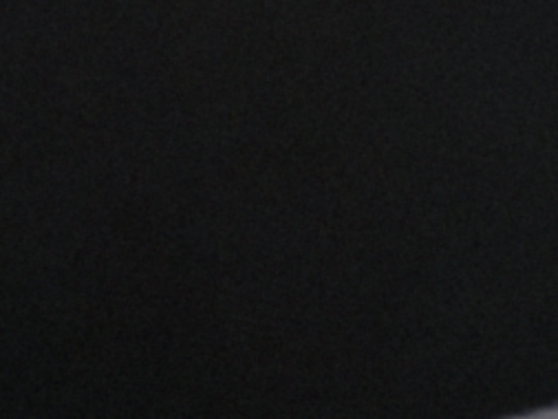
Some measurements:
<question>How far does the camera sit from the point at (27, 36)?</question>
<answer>7.8 cm</answer>
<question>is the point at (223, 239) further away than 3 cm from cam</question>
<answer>yes</answer>
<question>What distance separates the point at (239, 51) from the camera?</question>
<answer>7.6 cm</answer>
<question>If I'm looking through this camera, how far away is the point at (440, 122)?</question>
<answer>7.4 cm</answer>
